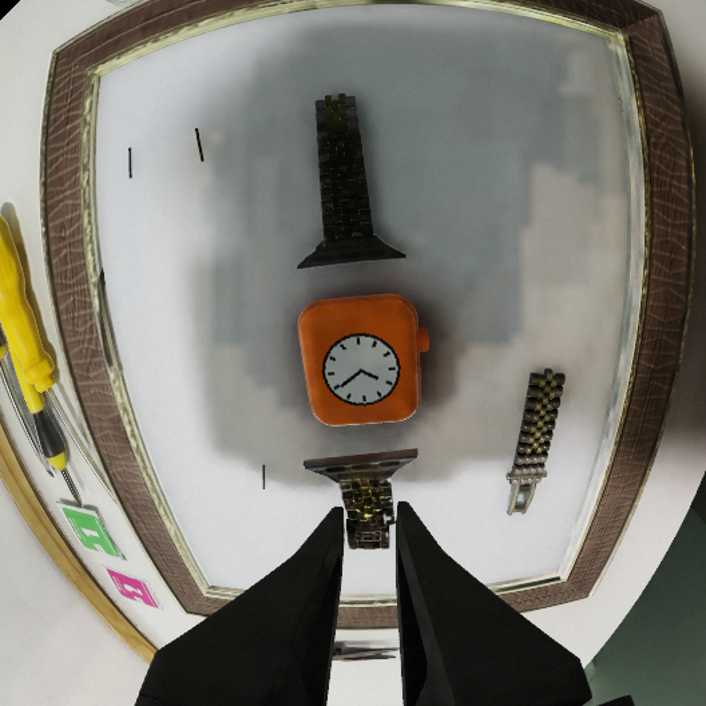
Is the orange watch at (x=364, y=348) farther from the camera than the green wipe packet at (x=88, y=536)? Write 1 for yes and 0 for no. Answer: 0
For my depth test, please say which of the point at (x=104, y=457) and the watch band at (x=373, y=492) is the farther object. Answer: the point at (x=104, y=457)
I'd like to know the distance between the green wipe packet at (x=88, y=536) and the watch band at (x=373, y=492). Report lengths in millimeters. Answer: About 204 mm.
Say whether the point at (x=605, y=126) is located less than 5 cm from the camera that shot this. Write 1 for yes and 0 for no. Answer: 0
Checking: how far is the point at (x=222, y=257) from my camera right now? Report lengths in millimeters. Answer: About 109 mm.
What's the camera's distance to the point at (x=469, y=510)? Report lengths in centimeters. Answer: The camera is 13.3 cm from the point at (x=469, y=510).
